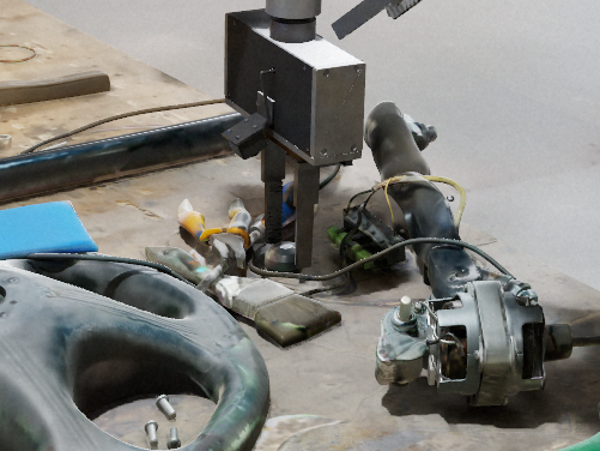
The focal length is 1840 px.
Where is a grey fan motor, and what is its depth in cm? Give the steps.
Position in the image: (490, 331)
Edges: (490, 405), (515, 296)
Apparent size = √((515 − 490)² + (405 − 296)²) = 112 px
Real size ≈ 8.0 cm
Distance = focal length × real size ÷ apparent size = 1840 × 8.0 ÷ 112 = 131.4 cm
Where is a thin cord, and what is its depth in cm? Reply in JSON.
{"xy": [44, 256], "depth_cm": 141.0}
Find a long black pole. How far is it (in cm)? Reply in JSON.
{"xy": [200, 144], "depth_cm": 172.1}
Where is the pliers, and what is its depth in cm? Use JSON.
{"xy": [224, 241], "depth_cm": 149.0}
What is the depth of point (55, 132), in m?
1.795
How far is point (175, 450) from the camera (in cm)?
118.4
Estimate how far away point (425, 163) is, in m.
1.557
